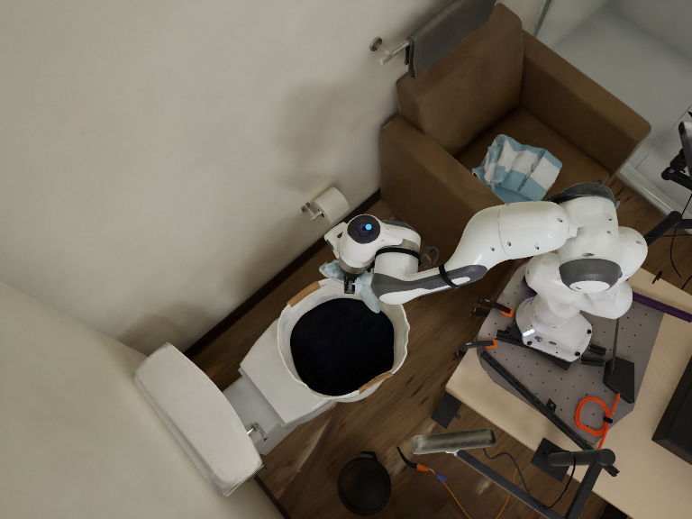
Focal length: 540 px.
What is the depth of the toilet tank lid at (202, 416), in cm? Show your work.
Real size ≈ 48.6 cm
Opposite edges: (155, 351), (247, 477)
Size in pixels = sqrt((247 - 155)^2 + (477 - 351)^2) = 156 px
Distance = focal length * real size / size in pixels = 540 * 48.6 / 156 = 168.2 cm
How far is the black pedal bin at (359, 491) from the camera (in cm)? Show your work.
Real size ≈ 20.3 cm
Opposite edges: (348, 462), (380, 510)
Size in pixels = sqrt((380 - 348)^2 + (510 - 462)^2) = 58 px
Distance = focal length * real size / size in pixels = 540 * 20.3 / 58 = 189.0 cm
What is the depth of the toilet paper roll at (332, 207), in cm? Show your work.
Real size ≈ 11.2 cm
Opposite edges: (322, 194), (339, 216)
Size in pixels = sqrt((339 - 322)^2 + (216 - 194)^2) = 28 px
Distance = focal length * real size / size in pixels = 540 * 11.2 / 28 = 216.0 cm
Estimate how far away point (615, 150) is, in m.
2.149
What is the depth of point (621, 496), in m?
1.494
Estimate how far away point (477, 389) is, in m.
1.621
